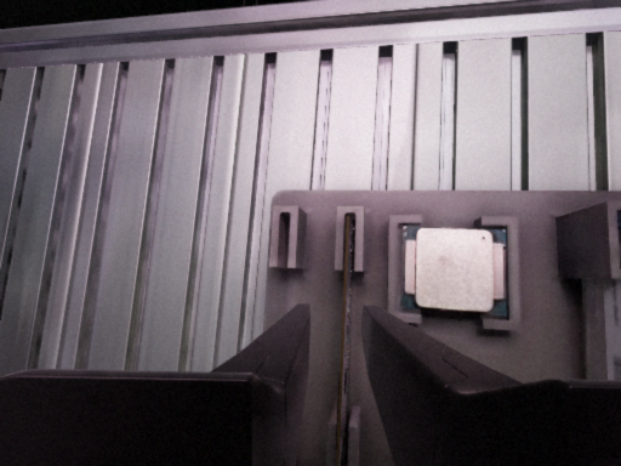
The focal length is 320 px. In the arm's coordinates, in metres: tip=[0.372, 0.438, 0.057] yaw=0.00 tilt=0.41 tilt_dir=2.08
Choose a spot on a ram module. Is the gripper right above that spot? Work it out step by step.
Ram module: pixel (341, 462)
Going straight down, the gripper lands at: (349, 302)
Offset right in the picture ≈ -0.003 m
Offset up in the picture ≈ -0.078 m
Picture right, in the arm's axes = (cos(yaw), sin(yaw)) = (cos(0.00), sin(0.00)) = (1.000, 0.000)
Picture up, in the arm's axes = (-sin(yaw), cos(yaw)) = (0.000, 1.000)
Move = offset right · picture right + offset up · picture up = -0.003 · (1.000, 0.000) + (-0.078) · (0.000, 1.000) = (-0.003, -0.078) m
Goal = tip + move = (0.372, 0.438) + (-0.003, -0.078) = (0.369, 0.360) m
Length of the move = √((-0.003)² + (-0.078)²) = 0.078 m
Lined up (within 0.02 m)? 0.078 ≥ 0.02, so no
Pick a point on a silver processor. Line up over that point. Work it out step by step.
Silver processor: pixel (459, 257)
Going straight down, the gripper lands at: (349, 302)
Offset right in the picture ≈ 0.057 m
Offset up in the picture ≈ 0.025 m
Picture right, in the arm's axes = (cos(yaw), sin(yaw)) = (cos(0.00), sin(0.00)) = (1.000, 0.000)
Picture up, in the arm's axes = (-sin(yaw), cos(yaw)) = (0.000, 1.000)
Move = offset right · picture right + offset up · picture up = 0.057 · (1.000, 0.000) + 0.025 · (0.000, 1.000) = (0.057, 0.025) m
Goal = tip + move = (0.372, 0.438) + (0.057, 0.025) = (0.429, 0.463) m
Length of the move = √(0.057² + 0.025²) = 0.062 m
Lined up to begin with (within 0.02 m)? 0.062 ≥ 0.02, so no
